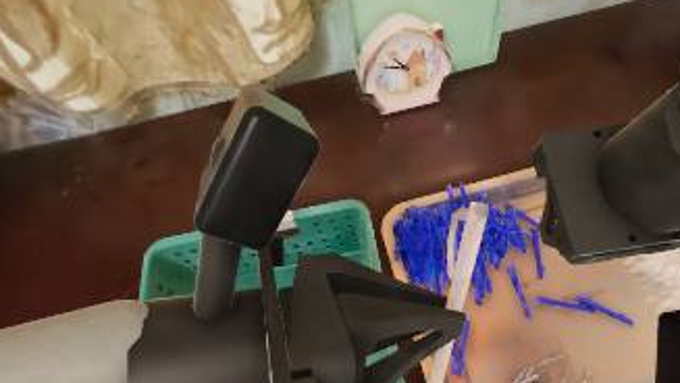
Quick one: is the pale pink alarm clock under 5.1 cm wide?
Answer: Nope.
